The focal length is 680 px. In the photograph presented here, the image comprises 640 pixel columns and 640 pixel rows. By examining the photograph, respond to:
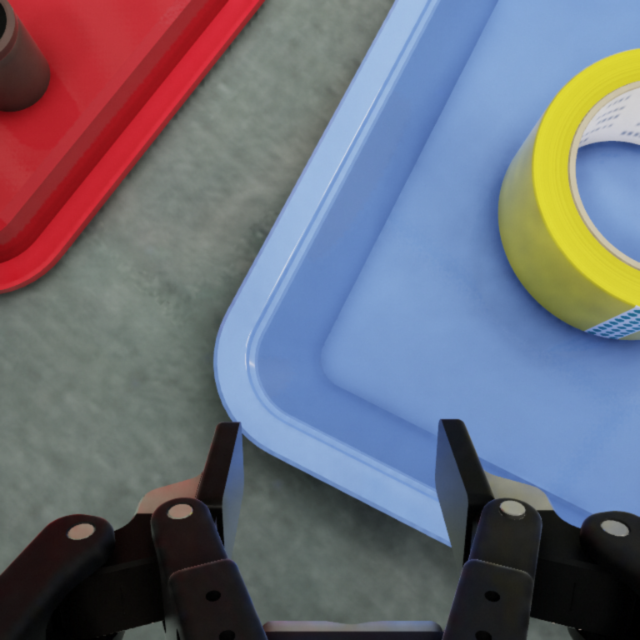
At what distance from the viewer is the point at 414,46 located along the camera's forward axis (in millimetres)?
292

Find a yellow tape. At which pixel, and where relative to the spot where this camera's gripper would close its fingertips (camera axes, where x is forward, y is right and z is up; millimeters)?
[537,233], offset (76, 79, 68)

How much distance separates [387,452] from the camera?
265 mm

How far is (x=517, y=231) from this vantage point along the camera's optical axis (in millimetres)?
281

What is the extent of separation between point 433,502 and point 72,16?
25.6 centimetres

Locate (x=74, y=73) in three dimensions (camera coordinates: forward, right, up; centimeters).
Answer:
(29.3, -10.6, 10.6)

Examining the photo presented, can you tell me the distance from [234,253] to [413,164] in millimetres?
92

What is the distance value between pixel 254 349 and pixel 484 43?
18.8 centimetres

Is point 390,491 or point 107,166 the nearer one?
point 390,491

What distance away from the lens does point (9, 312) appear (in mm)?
299

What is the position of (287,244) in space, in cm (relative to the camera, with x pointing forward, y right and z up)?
(26.7, -1.3, 3.0)

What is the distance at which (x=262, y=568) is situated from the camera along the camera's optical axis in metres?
0.280

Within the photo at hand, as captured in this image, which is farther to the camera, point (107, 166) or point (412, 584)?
point (107, 166)

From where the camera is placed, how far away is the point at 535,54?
1.064 feet

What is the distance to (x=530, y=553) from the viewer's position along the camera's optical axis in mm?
125

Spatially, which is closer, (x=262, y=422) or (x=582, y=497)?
(x=262, y=422)

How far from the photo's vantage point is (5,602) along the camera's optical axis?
0.113 meters

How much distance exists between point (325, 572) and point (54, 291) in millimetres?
169
